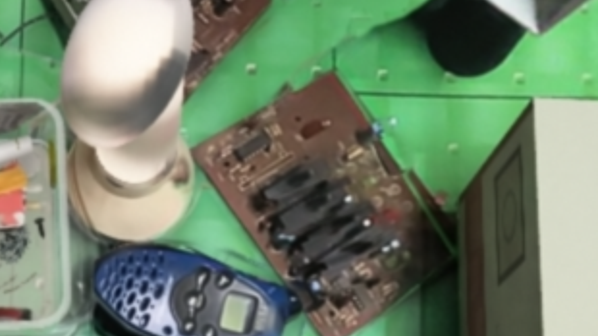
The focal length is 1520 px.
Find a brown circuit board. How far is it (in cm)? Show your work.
Location: (371, 226)
Opposite edges: (262, 106), (401, 298)
Apparent span = sqrt((401 - 262)^2 + (298 - 106)^2) = 237 px
Real span: about 13.0 cm
Distance from the camera = focal length * real span / apparent span = 1520 * 13.0 / 237 = 83.4 cm
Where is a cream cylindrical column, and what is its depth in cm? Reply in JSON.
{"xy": [118, 55], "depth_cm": 60.5}
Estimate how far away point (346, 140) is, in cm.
83.6
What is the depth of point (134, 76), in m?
0.604
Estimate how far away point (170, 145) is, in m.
0.711
